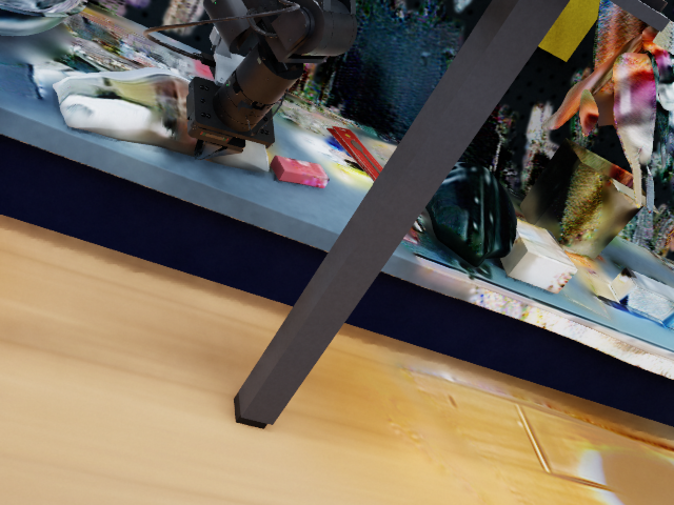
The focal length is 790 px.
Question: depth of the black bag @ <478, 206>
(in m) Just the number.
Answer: 1.163

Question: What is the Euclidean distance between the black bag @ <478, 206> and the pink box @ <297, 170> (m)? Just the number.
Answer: 0.281

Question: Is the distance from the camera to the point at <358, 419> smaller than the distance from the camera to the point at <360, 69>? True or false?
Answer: true

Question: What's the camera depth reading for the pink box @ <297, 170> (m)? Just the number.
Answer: 1.072

